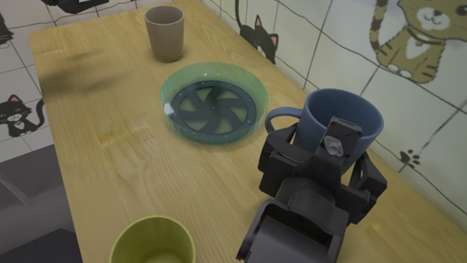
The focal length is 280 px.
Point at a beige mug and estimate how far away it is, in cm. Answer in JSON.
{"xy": [166, 30], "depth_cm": 59.5}
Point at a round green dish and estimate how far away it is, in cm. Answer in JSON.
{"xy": [227, 98], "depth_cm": 56.8}
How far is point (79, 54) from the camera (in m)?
0.680
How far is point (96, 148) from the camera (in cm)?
49.6
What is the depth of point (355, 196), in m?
0.268
